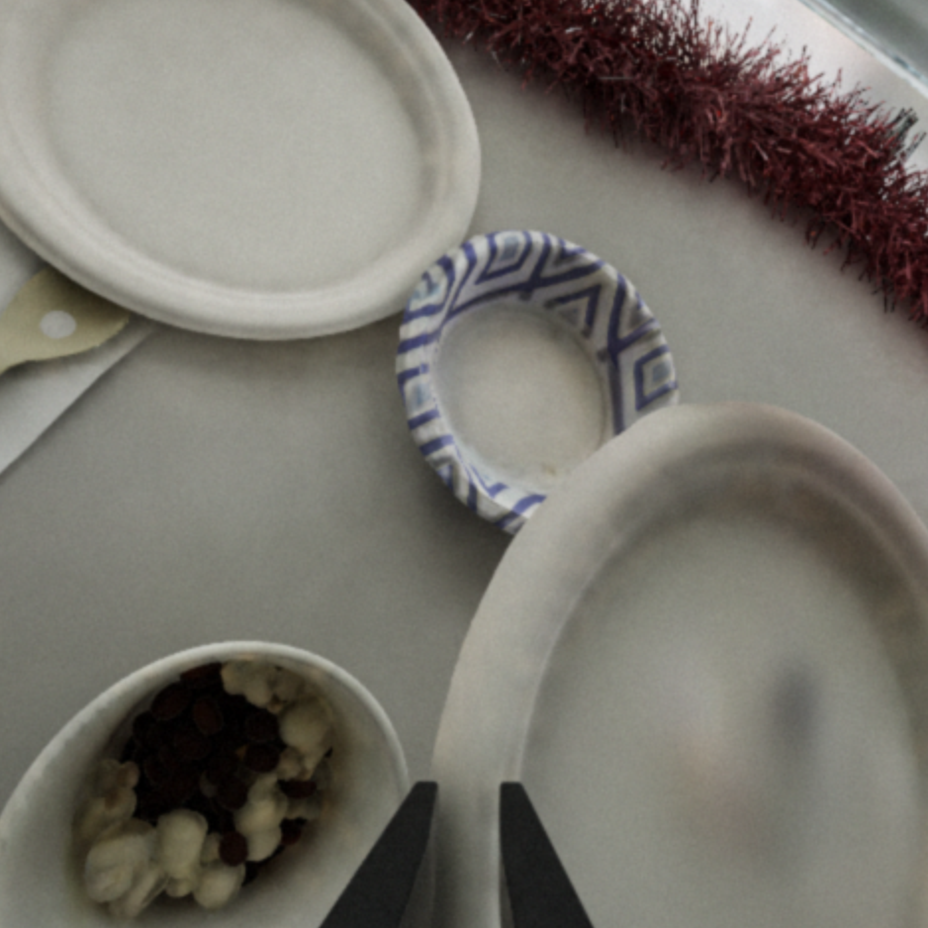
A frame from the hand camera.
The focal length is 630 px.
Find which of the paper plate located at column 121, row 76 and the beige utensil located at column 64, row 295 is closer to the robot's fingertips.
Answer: beige utensil
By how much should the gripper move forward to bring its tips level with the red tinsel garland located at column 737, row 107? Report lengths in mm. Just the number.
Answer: 339
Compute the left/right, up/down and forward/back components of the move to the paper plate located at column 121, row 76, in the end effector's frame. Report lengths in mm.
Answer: 163 left, 174 up, 224 forward
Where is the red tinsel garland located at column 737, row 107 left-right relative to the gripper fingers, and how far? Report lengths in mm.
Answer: 152 right
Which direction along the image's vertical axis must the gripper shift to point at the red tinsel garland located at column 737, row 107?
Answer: up
